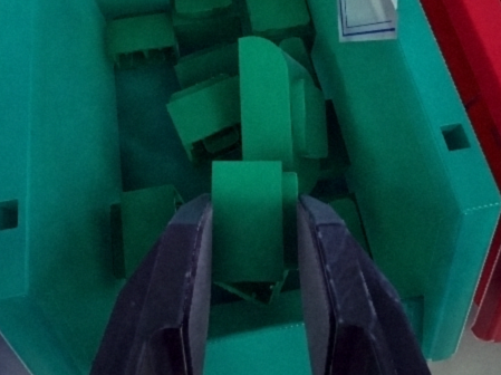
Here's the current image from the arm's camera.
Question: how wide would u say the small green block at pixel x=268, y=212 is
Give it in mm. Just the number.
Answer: 22

